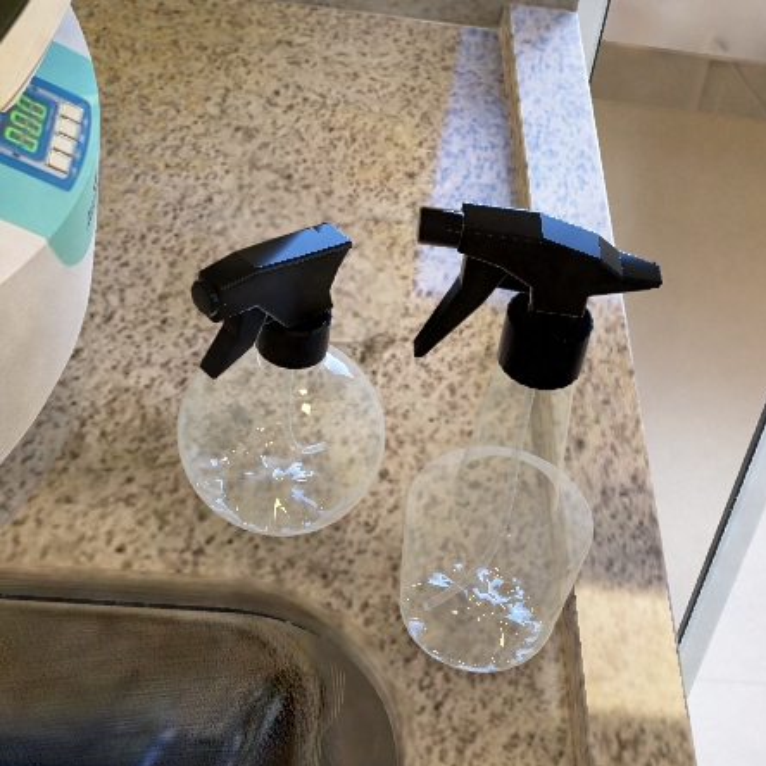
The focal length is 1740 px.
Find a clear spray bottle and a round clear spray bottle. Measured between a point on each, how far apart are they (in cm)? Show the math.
Clear spray bottle: at (530, 546), depth ≈ 75.2 cm
Round clear spray bottle: at (249, 432), depth ≈ 77.8 cm
Gap in the image plane ≈ 13.6 cm
Depth gap = 77.8 - 75.2 = 2.6 cm
Total distance = √(gap in the image plane² + depth gap²) = √(13.6² + 2.6²) = 13.8 cm
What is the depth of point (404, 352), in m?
0.942
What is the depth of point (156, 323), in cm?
91.9
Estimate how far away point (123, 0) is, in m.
1.111
